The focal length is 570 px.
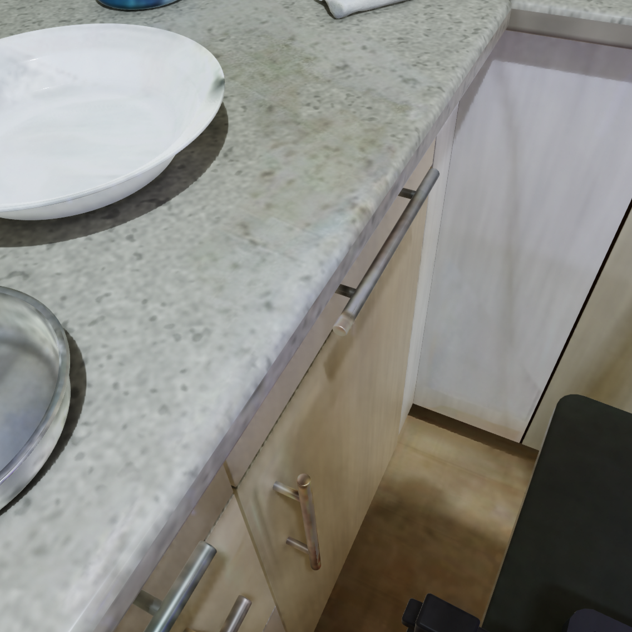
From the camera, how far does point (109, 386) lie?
0.274 m

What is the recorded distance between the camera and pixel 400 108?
1.401ft

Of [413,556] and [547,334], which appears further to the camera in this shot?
[413,556]

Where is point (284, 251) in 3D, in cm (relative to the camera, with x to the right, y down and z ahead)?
(-1.8, -3.7, 33.0)

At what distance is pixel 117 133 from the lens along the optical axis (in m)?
0.412

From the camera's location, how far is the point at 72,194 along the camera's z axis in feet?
1.011

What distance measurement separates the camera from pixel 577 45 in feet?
1.877

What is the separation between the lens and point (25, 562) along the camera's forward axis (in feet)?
0.726

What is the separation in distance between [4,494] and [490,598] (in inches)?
9.24

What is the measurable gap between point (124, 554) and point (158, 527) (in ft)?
0.055

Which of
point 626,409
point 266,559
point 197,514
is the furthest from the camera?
point 626,409

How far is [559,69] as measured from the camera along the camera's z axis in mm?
595

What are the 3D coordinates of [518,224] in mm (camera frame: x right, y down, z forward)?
(266, -120, 749)

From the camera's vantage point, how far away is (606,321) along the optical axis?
0.795m

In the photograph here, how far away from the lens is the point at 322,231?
34.0 centimetres

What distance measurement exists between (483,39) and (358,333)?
0.289m

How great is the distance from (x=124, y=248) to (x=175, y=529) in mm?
167

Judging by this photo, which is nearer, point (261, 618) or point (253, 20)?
point (253, 20)

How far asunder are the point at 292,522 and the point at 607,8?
0.573 meters

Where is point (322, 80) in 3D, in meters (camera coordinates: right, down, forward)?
(0.005, -0.188, 0.460)

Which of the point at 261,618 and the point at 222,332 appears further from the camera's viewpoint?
the point at 261,618

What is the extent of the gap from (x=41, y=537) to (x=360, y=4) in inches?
19.91

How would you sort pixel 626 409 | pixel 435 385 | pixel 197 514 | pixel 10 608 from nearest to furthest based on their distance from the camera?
pixel 10 608 → pixel 197 514 → pixel 626 409 → pixel 435 385
